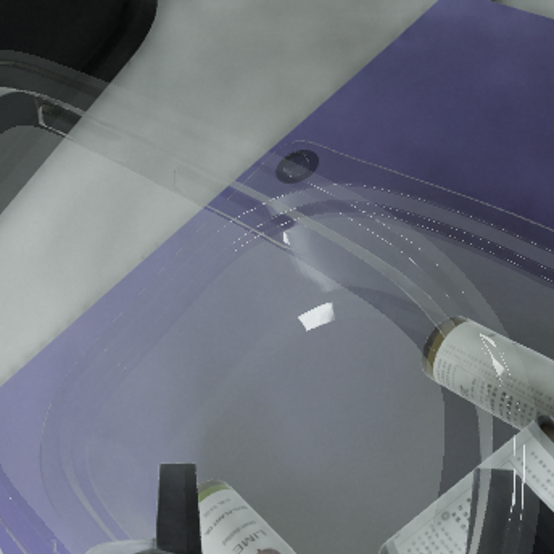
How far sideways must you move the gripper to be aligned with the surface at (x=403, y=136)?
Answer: 7 cm right
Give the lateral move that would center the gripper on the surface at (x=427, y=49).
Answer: 9 cm right
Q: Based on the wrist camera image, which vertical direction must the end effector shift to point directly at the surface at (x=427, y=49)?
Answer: Up
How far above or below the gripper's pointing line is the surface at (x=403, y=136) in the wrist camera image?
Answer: 7 cm up
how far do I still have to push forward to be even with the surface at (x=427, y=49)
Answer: Roughly 26 cm
